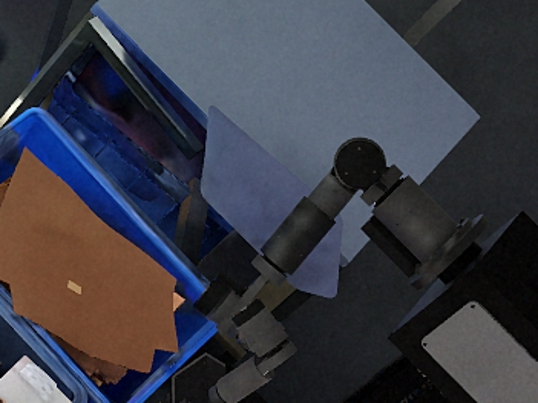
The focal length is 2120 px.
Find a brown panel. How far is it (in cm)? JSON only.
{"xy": [51, 249], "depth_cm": 363.3}
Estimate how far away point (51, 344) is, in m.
3.510
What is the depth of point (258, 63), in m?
4.402
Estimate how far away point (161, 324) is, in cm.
365.5
